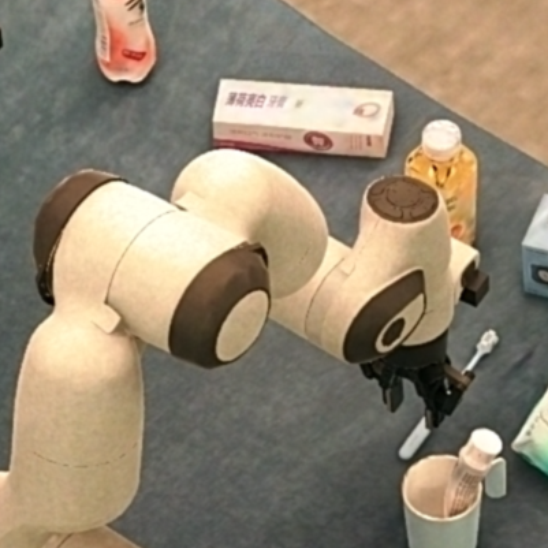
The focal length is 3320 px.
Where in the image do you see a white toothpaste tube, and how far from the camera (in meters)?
(459, 494), 3.256 meters

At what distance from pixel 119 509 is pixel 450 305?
51.9 centimetres

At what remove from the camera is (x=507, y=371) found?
3.497 m

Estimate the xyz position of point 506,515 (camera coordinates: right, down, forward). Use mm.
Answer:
(236, 246, 3382)

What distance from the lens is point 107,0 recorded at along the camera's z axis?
3.662m

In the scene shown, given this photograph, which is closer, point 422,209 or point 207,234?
point 207,234

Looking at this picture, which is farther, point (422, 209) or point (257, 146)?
point (257, 146)

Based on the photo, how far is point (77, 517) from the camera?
282.8cm

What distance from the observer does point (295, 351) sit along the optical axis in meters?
3.527

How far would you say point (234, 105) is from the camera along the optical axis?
12.115 ft

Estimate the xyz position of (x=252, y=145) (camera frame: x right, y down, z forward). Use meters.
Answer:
(-0.024, -0.143, 3.702)

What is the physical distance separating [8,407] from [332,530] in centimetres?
37.8

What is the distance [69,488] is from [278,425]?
0.686 metres

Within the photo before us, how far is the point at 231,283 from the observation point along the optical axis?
2723mm

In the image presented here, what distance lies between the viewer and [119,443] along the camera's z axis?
2.787 meters

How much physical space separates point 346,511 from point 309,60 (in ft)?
2.049

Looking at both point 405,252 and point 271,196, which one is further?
point 405,252

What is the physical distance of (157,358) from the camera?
3.530m
